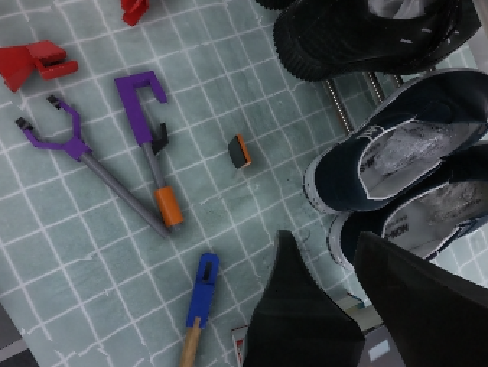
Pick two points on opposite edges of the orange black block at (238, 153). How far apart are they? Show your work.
Real size: about 3.6 cm
Edges: (232, 138), (243, 166)
Size in pixels = sqrt((243 - 232)^2 + (166 - 138)^2) = 30 px
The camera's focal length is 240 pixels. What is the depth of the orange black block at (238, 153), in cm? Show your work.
Distance = focal length * real size / size in pixels = 240 * 3.6 / 30 = 28.8 cm
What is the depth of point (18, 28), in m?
0.27
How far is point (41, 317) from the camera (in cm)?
25.9
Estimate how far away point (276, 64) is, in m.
0.34
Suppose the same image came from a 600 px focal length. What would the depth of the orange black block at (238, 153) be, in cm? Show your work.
Distance = focal length * real size / size in pixels = 600 * 3.6 / 30 = 72.0 cm
